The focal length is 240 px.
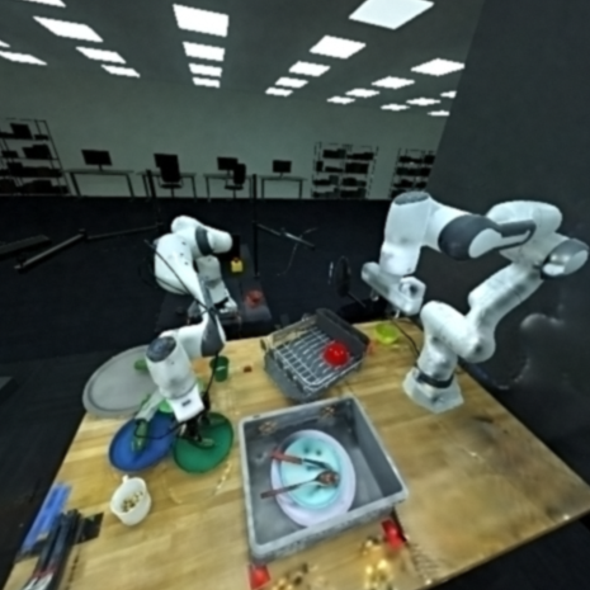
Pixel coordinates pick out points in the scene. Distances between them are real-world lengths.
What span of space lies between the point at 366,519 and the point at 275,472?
0.260 m

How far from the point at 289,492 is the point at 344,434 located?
25.5 cm

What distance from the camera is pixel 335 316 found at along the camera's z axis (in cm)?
118.0

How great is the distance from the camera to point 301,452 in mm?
783

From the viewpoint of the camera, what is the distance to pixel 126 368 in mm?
1013

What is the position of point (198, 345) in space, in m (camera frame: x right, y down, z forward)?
(-0.258, 0.135, 0.651)

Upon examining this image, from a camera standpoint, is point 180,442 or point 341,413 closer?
point 180,442

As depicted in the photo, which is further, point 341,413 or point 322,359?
point 322,359

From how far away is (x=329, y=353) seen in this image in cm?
105.0

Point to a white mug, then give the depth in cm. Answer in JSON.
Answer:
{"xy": [136, 514], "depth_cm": 59.9}

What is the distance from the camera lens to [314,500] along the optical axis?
26.80 inches

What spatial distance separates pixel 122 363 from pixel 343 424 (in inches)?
36.70

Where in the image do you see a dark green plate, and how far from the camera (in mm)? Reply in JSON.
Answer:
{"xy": [211, 459], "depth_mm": 750}

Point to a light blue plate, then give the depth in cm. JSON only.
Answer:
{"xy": [315, 494], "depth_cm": 69.3}

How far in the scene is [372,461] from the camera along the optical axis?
0.746 meters

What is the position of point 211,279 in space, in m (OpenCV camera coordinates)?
(-0.441, -0.081, 1.271)

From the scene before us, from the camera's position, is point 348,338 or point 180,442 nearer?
point 180,442

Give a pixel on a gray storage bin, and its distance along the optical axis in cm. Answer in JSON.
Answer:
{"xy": [378, 482], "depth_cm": 72.2}

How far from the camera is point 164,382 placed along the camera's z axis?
1.886 feet

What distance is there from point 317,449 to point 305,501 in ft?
0.468

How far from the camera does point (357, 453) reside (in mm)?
797
